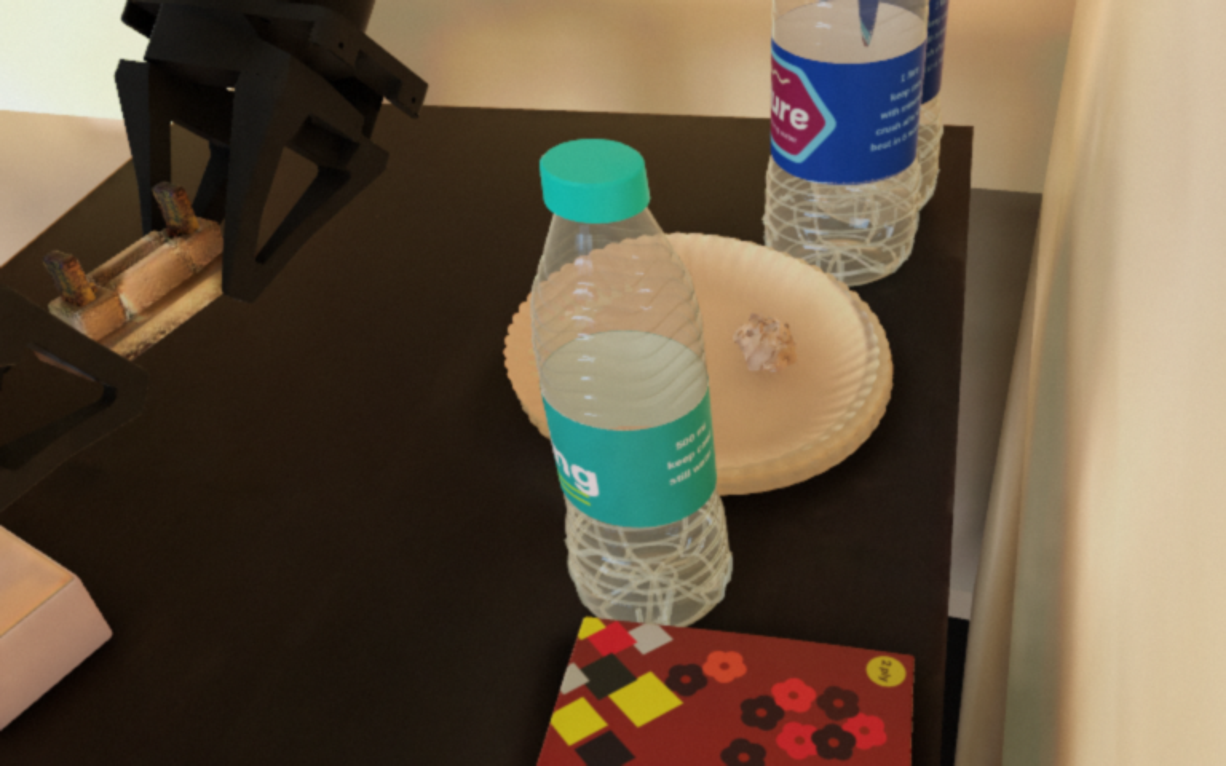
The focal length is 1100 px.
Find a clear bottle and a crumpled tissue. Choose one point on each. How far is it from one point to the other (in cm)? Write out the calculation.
Clear bottle: pixel (613, 485), depth ≈ 41.0 cm
Crumpled tissue: pixel (759, 340), depth ≈ 55.0 cm
Difference across the image ≈ 9.4 cm
Depth difference = 55.0 − 41.0 = 14.0 cm
Distance = √(difference across the image² + depth difference²) = √(9.4² + 14.0²) = 16.9 cm
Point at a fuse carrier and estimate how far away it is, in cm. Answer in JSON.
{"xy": [112, 304], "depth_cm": 37.1}
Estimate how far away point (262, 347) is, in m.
0.659
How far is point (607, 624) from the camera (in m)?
0.452
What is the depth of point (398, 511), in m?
0.542
